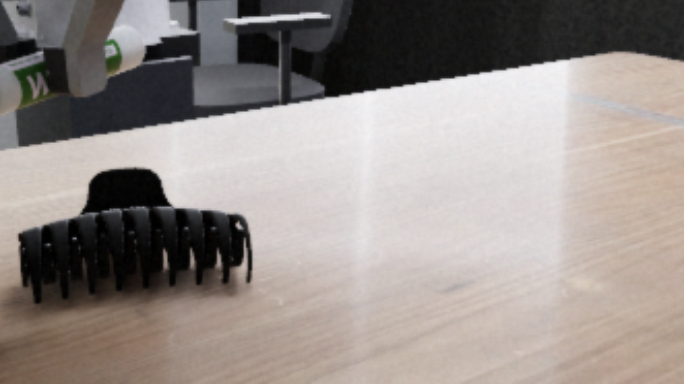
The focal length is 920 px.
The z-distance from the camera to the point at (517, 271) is forty-five centimetres.
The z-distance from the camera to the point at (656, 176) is sixty centimetres.
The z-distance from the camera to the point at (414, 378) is thirty-five centimetres.
